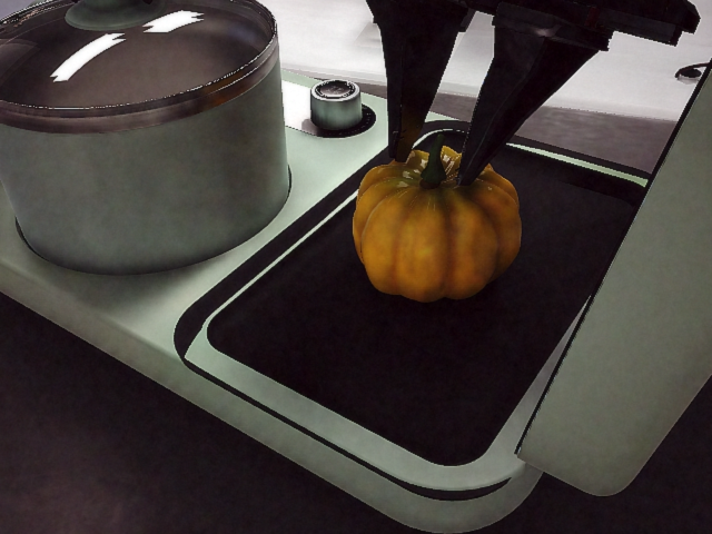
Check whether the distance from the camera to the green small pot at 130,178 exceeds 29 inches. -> No.
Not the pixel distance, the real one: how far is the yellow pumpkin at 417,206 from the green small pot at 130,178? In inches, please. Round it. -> 5
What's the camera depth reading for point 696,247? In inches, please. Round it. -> 6
